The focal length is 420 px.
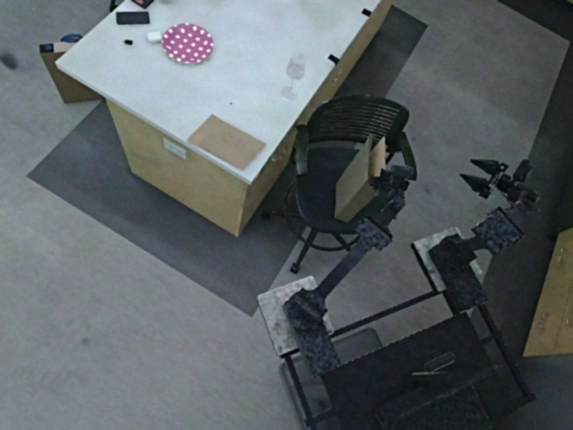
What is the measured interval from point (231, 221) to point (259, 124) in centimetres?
66.8

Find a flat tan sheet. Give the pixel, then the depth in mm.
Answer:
[243,145], 1741 mm

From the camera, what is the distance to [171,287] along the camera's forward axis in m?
2.380

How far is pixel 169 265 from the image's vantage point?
7.947 ft

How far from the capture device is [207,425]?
2158 mm

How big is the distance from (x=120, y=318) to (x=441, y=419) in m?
1.676

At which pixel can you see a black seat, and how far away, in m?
[323,168], 2.167 m

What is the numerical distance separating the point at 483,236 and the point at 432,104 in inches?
91.75

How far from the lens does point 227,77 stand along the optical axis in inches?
73.30

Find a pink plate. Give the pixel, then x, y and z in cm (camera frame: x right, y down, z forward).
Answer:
(189, 46), at (-43.7, -75.8, 188.5)

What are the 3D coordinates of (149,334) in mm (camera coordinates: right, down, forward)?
(-739, 647, 2269)

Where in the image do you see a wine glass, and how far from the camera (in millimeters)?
(298,72), 1701 millimeters

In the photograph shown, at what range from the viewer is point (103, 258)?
2374mm

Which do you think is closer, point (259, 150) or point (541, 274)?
point (259, 150)

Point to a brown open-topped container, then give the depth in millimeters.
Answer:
(350, 200), 1872 millimeters

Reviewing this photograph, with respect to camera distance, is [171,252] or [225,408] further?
[171,252]

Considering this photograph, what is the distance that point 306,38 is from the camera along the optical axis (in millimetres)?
2024

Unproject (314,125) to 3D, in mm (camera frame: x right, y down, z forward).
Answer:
(130, -412, 1941)

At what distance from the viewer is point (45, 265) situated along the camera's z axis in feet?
7.568

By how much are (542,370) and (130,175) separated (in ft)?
8.462

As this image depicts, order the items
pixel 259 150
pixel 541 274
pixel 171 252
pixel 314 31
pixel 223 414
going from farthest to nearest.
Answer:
pixel 541 274
pixel 171 252
pixel 223 414
pixel 314 31
pixel 259 150

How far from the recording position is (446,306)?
2.622m
